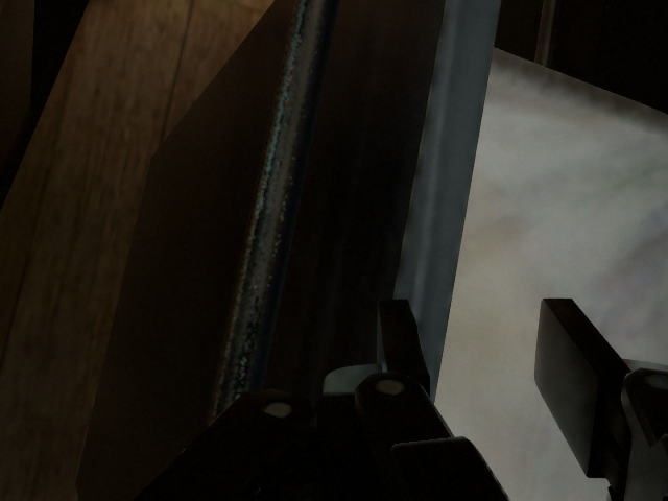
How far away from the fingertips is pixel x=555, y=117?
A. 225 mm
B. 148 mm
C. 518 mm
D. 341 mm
D
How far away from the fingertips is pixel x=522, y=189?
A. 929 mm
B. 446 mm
B
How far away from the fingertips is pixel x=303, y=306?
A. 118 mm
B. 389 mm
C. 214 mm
A
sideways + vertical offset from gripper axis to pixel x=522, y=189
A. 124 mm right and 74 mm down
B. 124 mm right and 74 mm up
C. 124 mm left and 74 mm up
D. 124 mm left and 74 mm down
A
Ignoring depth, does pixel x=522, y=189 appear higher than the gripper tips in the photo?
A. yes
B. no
A
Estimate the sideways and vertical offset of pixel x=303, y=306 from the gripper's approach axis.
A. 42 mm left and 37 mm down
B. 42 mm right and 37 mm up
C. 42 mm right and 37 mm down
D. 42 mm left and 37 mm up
A
